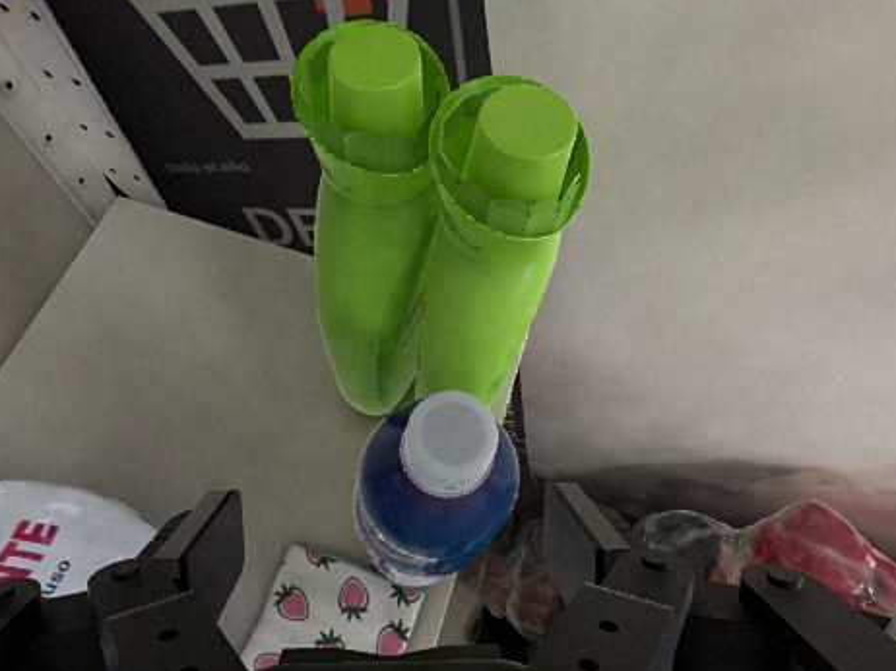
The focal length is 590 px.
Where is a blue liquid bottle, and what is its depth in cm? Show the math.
Location: (419, 528)
Opposite edges: (357, 474), (506, 519)
Span in the image = sqrt((506 - 357)**2 + (519 - 474)**2) = 156 px
Real span ~ 6.1 cm
Depth = focal length * real span / span in the image = 590 * 6.1 / 156 = 23.1 cm
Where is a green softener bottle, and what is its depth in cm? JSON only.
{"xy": [472, 332], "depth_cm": 27.4}
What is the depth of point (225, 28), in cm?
38.1
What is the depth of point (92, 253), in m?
0.544
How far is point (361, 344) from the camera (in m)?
0.329
